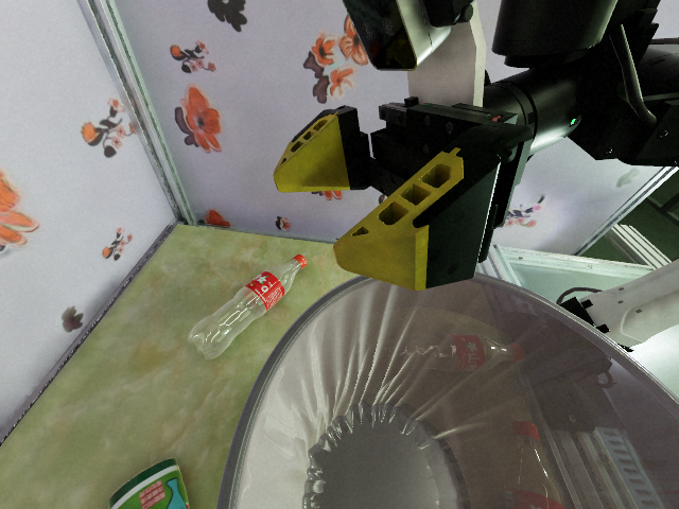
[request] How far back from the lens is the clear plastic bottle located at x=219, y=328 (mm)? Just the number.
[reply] 389
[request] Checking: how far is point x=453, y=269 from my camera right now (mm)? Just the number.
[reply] 117
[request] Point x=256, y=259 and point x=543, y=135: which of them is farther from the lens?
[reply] point x=256, y=259
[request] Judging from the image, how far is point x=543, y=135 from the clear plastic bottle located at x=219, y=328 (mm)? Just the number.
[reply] 426
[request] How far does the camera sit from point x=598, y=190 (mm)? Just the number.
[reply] 563
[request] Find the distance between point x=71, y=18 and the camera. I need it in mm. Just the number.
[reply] 360
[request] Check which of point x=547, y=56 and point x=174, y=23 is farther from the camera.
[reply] point x=174, y=23
